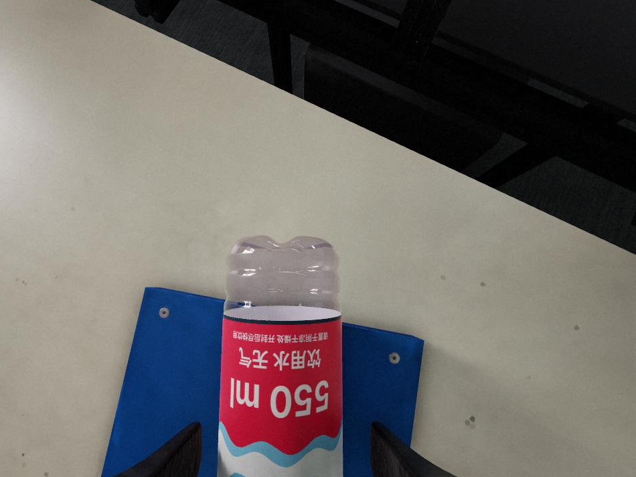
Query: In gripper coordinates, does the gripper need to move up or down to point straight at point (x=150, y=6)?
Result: up
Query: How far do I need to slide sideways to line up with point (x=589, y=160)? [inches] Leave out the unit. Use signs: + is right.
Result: 11.8
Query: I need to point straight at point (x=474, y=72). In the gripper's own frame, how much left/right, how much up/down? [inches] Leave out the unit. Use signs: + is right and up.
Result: [7.3, 11.1]
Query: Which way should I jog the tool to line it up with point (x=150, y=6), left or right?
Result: left
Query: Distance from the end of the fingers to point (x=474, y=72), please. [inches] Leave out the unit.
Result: 14.0
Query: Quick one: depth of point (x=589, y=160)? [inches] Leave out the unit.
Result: 10.5
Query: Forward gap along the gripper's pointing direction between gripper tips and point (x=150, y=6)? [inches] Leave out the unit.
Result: 4.7
